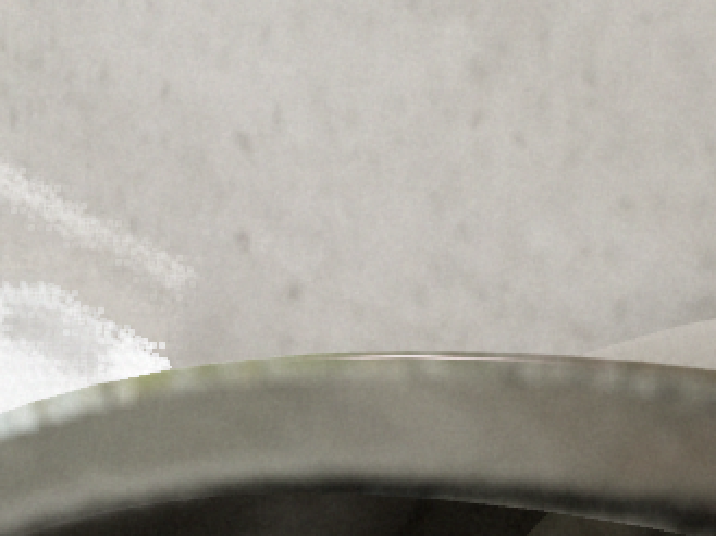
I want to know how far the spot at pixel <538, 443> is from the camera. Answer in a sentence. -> Looking through the camera, the spot at pixel <538, 443> is about 2.4 cm away.
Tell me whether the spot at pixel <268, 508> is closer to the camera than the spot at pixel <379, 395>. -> No.
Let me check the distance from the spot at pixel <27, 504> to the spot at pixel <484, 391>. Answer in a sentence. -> The distance separating the spot at pixel <27, 504> and the spot at pixel <484, 391> is roughly 2.3 cm.
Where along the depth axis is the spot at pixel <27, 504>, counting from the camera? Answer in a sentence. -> Measured from the camera, the spot at pixel <27, 504> is 3.9 cm away.
